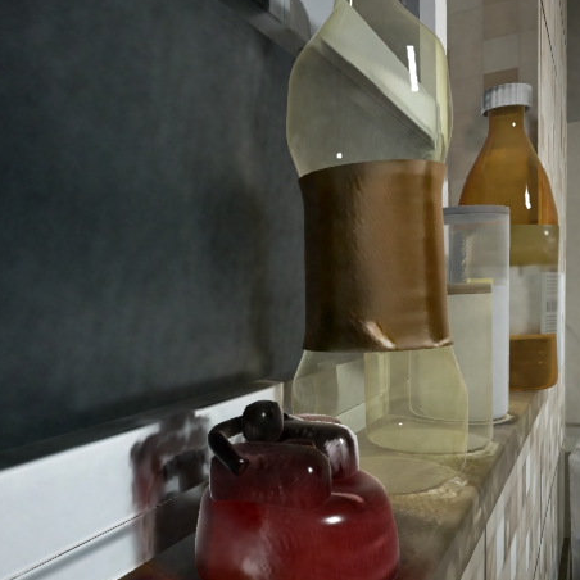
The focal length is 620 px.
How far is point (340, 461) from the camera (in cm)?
17.1
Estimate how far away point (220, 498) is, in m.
0.158
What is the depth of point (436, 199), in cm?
23.3
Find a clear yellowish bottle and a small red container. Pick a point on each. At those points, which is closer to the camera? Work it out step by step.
Clear yellowish bottle: pixel (379, 154), depth ≈ 22.1 cm
Small red container: pixel (289, 507), depth ≈ 14.9 cm
Comparison: 14.9 < 22.1
Closer: small red container
